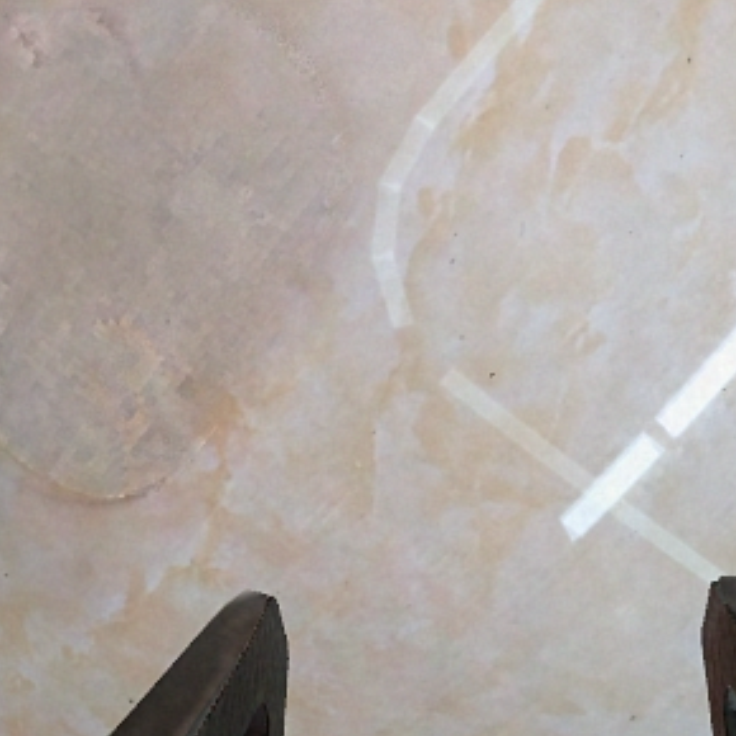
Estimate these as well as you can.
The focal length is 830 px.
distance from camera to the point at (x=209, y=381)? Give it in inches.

8.4

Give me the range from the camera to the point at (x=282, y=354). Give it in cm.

20.9

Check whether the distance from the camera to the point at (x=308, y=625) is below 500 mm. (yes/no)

yes

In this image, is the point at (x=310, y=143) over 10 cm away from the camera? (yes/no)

yes

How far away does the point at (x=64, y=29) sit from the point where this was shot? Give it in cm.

18.8

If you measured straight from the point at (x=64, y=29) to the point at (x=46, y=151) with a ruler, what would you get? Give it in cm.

3.1

